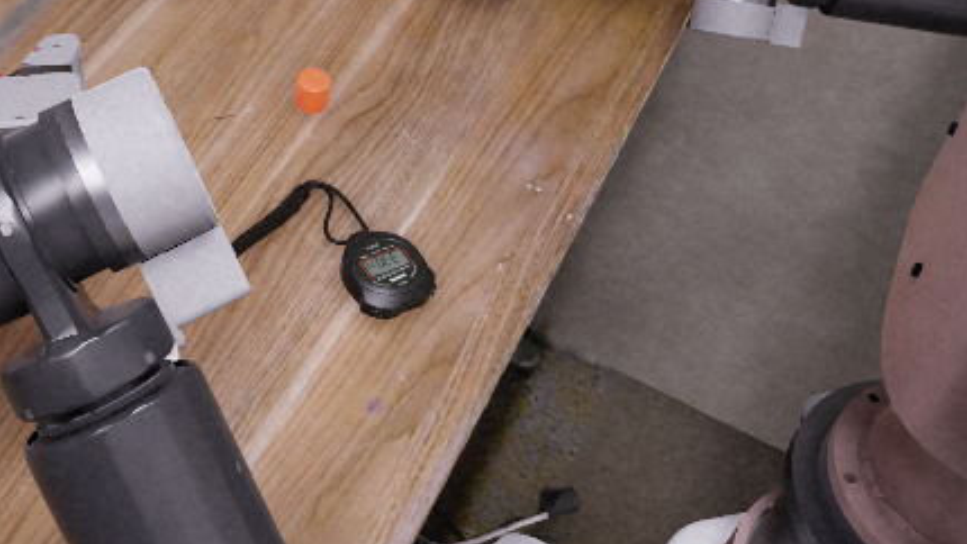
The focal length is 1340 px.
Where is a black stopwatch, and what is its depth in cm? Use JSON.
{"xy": [396, 288], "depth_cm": 92.8}
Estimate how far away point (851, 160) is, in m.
1.547
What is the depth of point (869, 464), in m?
0.744
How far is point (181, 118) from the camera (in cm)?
103.9
